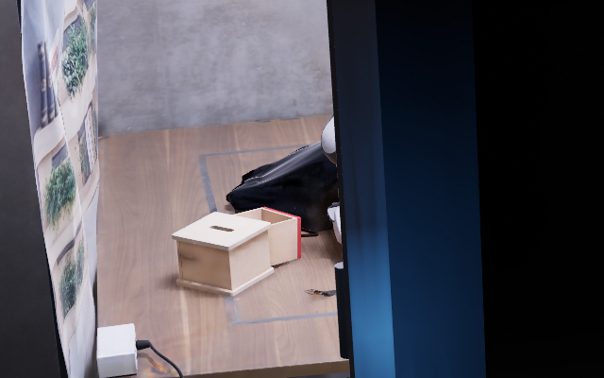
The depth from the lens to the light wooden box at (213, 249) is 13.7 feet.
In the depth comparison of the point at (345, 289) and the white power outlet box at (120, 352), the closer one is the point at (345, 289).
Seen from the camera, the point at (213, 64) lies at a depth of 17.0 feet.
